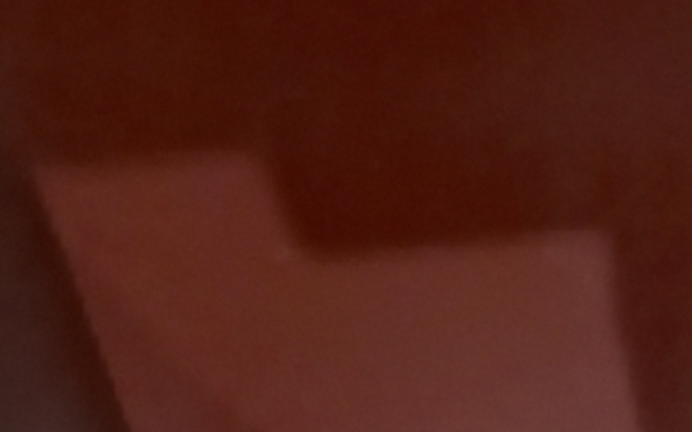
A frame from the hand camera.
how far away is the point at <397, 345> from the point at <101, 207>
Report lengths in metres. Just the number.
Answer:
0.042
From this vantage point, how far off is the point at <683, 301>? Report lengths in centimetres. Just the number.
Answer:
12.6
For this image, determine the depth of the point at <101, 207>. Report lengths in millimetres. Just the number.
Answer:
130
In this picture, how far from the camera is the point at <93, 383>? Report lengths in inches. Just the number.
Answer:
5.3
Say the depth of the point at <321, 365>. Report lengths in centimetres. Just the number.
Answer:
13.2
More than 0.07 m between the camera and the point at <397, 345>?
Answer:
Yes
